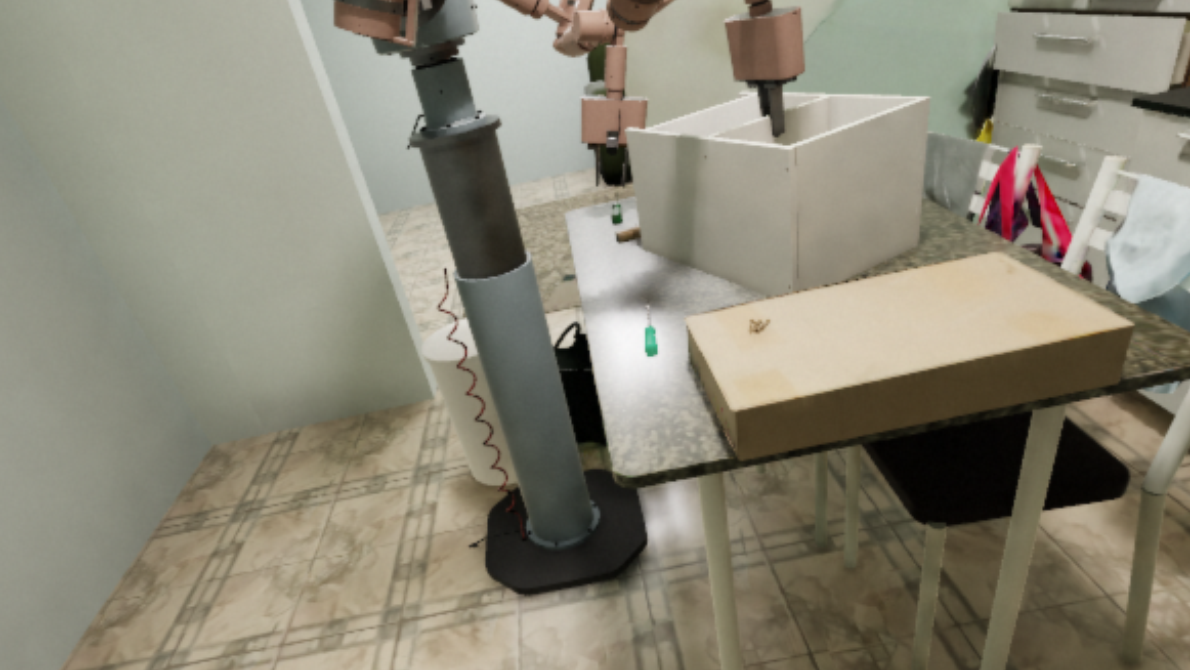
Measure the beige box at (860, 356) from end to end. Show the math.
Actual span ≈ 47.3 cm
Opposite edges: (704, 389), (1103, 307)
Span in pixels = √((1103 - 704)² + (389 - 307)²) = 407 px
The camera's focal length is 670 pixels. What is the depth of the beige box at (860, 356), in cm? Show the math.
Distance = focal length × actual span / span in pixels = 670 × 47.3 / 407 = 77.9 cm
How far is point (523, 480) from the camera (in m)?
1.724
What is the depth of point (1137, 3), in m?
1.628
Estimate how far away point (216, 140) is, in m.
2.155
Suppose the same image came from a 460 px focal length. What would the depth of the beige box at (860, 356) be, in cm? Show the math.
Distance = focal length × actual span / span in pixels = 460 × 47.3 / 407 = 53.5 cm
